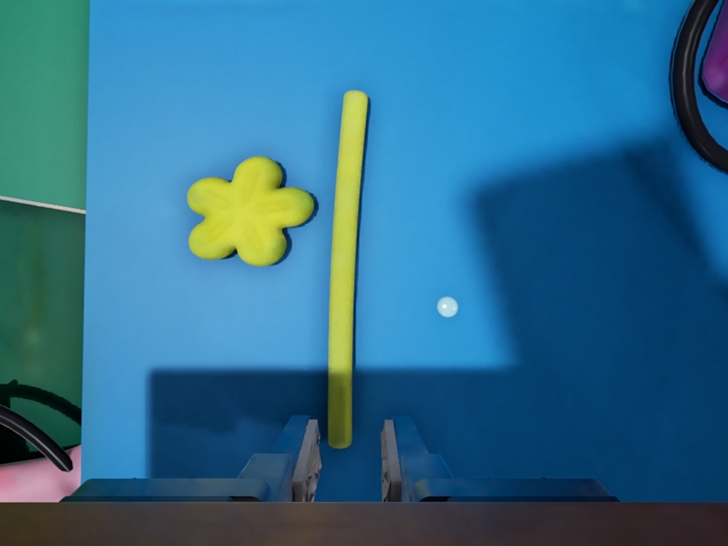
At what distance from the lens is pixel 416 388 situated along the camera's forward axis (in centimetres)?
18.1

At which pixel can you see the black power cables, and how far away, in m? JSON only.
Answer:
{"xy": [31, 436], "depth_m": 0.185}

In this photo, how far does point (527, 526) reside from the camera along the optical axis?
0.238ft

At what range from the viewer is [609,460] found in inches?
7.17

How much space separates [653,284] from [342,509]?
0.444 ft

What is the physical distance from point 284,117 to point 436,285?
0.205 feet

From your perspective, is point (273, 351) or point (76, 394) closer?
point (273, 351)

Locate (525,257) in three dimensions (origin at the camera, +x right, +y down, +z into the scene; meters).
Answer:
(0.045, -0.004, 0.180)

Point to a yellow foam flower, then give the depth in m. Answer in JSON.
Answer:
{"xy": [256, 227], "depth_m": 0.170}

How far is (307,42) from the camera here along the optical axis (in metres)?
0.18

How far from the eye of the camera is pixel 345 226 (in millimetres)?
173

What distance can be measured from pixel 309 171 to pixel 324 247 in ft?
0.07

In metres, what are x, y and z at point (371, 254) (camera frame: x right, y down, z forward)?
(0.002, -0.005, 0.180)

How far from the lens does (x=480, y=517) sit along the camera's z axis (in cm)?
7.5

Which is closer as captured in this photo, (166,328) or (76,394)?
(166,328)

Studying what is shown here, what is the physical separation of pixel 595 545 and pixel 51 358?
7.35 inches

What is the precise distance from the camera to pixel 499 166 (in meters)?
0.18

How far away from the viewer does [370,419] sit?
181 millimetres
